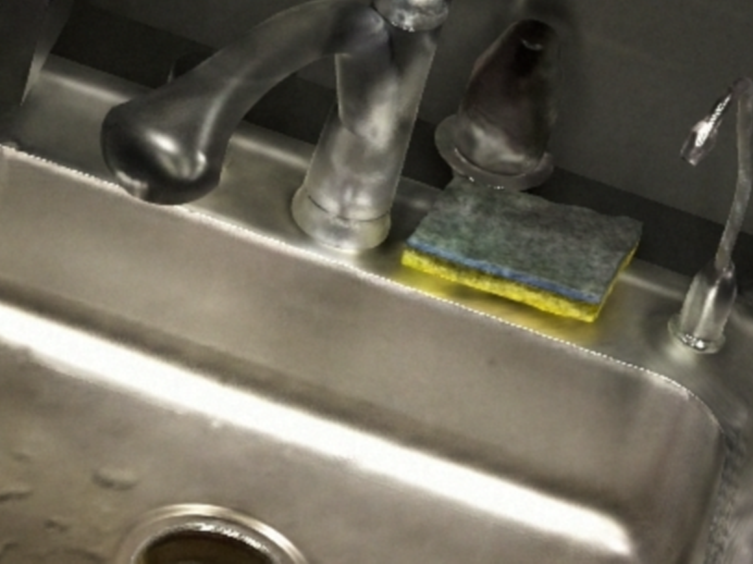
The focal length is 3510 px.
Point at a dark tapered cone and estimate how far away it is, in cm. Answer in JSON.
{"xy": [489, 108], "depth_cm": 199.8}
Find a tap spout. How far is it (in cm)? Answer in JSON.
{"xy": [169, 163], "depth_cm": 169.6}
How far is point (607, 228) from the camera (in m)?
2.006
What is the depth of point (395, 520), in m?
1.990
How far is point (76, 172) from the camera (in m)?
1.953
